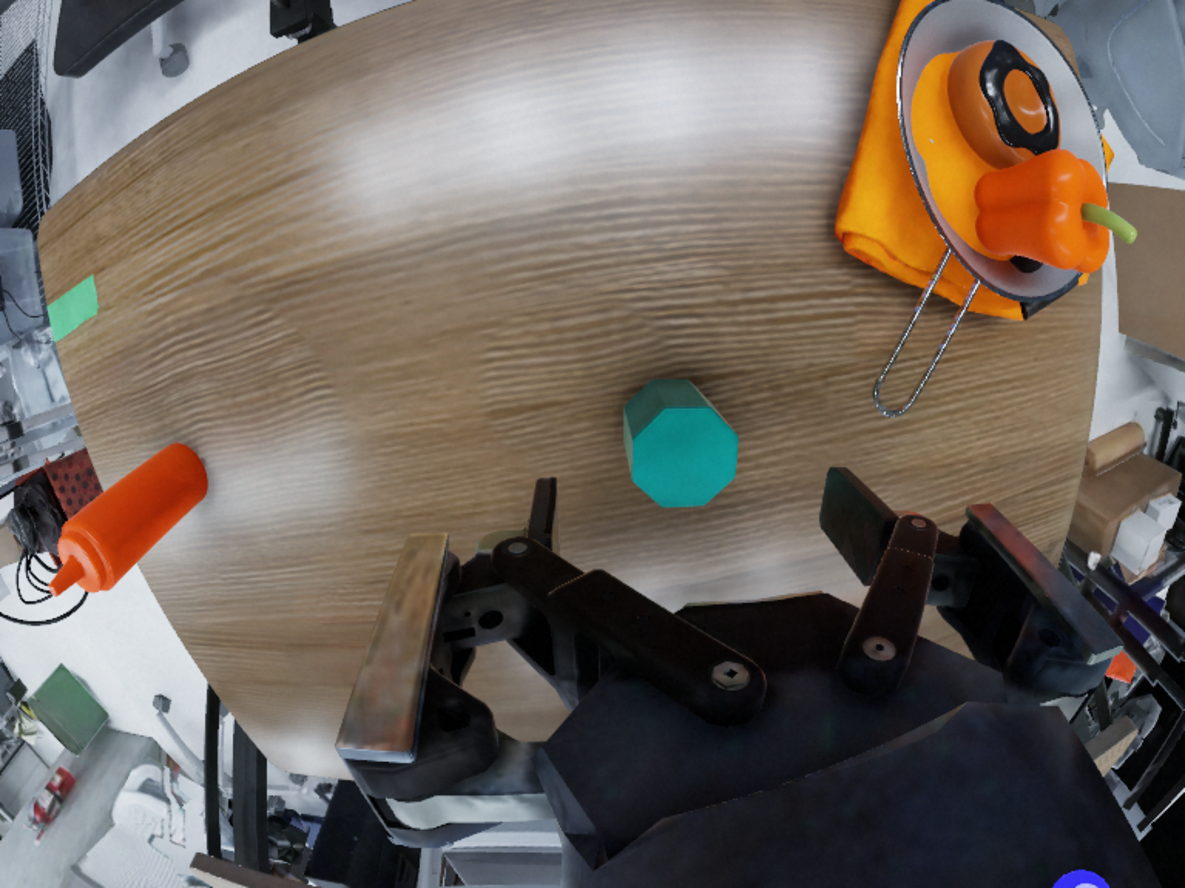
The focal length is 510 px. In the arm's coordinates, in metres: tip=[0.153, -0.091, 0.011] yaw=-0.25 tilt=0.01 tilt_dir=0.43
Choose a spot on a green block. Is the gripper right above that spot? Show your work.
Green block: pixel (673, 455)
Where the gripper would land: (686, 470)
Error right in the picture ~ -0.004 m
Error up in the picture ~ 0.005 m
Picture right, in the arm's axes = (cos(yaw), sin(yaw)) = (cos(-0.25), sin(-0.25)) = (0.969, -0.247)
Picture up, in the arm's axes = (-sin(yaw), cos(yaw)) = (0.247, 0.969)
Move = error right * picture right + error up * picture up = -0.004 * (0.969, -0.247) + 0.005 * (0.247, 0.969) = (-0.003, 0.006) m
Target = tip + move = (0.153, -0.091) + (-0.003, 0.006) = (0.150, -0.085) m
Distance to move = sqrt((-0.003)**2 + 0.006**2) = 0.007 m
Lined up (within 0.02 m)? 0.007 < 0.02, so yes
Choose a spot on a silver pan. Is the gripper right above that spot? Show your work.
Silver pan: pixel (955, 19)
Where the gripper would land: (686, 470)
Error right in the picture ~ 0.122 m
Error up in the picture ~ 0.189 m
Picture right, in the arm's axes = (cos(yaw), sin(yaw)) = (cos(-0.25), sin(-0.25)) = (0.969, -0.247)
Picture up, in the arm's axes = (-sin(yaw), cos(yaw)) = (0.247, 0.969)
Move = error right * picture right + error up * picture up = 0.122 * (0.969, -0.247) + 0.189 * (0.247, 0.969) = (0.165, 0.153) m
Target = tip + move = (0.153, -0.091) + (0.165, 0.153) = (0.318, 0.062) m
Distance to move = sqrt(0.165**2 + 0.153**2) = 0.225 m
Lined up (within 0.02 m)? 0.225 >= 0.02, so no
